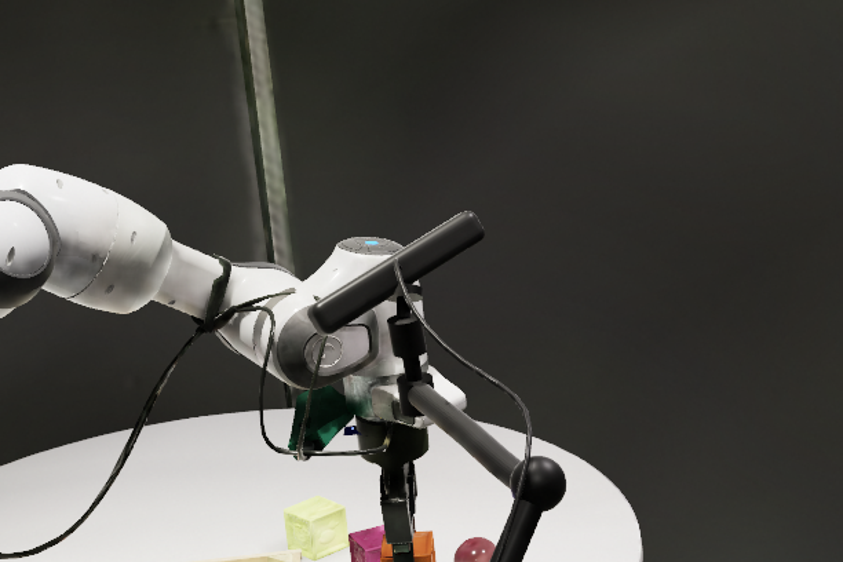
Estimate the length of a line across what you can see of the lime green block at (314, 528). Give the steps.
Physical size ≈ 7.4 cm
Endpoints: (286, 532), (347, 524)
Size in the image = √((347 - 286)² + (532 - 524)²) = 62 px
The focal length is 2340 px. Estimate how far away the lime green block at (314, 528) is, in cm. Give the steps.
Depth = focal length · physical size / size in the image = 2340 · 7.4 / 62 = 279.3 cm
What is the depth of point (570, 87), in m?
3.387
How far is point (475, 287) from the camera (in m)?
3.453
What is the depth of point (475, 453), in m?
1.874
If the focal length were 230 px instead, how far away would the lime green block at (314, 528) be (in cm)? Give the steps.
Depth = focal length · physical size / size in the image = 230 · 7.4 / 62 = 27.5 cm
